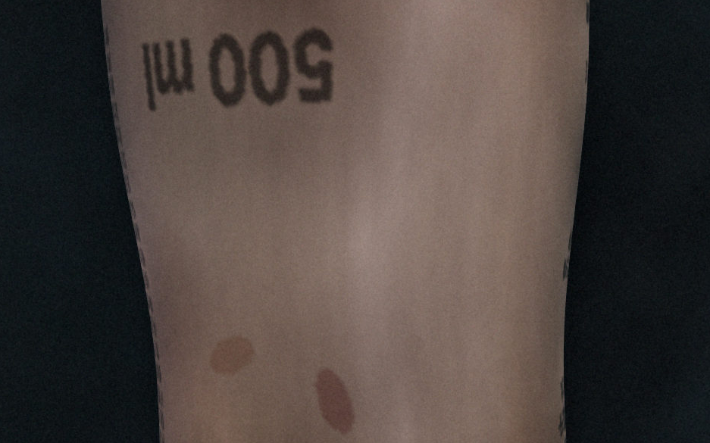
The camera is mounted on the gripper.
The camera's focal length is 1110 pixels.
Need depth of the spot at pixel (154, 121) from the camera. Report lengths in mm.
132 mm
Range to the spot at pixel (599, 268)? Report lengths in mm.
188 mm
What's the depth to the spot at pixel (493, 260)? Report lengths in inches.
5.1 in
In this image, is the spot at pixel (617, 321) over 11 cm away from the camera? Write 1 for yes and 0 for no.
1
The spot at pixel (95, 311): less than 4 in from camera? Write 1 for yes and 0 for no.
0
